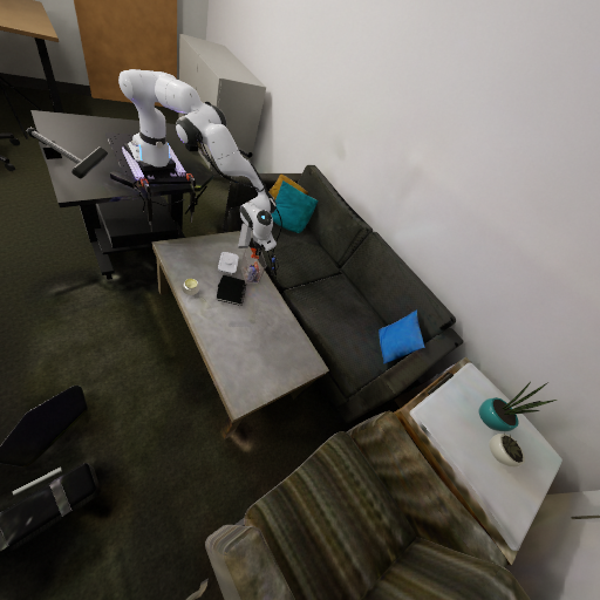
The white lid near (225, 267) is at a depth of one hundred sixty-four centimetres.
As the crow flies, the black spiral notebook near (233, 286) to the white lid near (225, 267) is fourteen centimetres.
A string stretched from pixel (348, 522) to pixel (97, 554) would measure one hundred two centimetres.
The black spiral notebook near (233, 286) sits one hundred fifty-nine centimetres from the camera.
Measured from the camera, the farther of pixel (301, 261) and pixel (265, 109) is pixel (265, 109).
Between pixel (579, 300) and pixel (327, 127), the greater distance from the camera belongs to pixel (327, 127).
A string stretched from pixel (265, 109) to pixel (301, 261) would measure one hundred seventy-eight centimetres.
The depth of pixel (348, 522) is one hundred eight centimetres.
